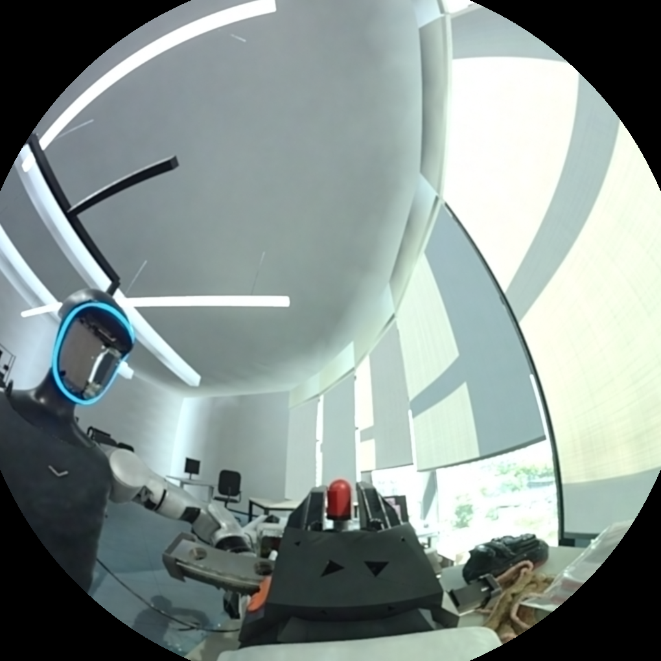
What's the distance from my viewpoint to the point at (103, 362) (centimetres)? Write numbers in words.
twenty-one centimetres
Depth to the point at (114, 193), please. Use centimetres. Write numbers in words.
fifty-three centimetres
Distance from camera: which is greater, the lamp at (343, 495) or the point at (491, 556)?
the point at (491, 556)
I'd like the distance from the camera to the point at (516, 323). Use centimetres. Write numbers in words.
eighty-eight centimetres
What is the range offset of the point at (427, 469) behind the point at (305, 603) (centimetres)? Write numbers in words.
one hundred fifty-four centimetres
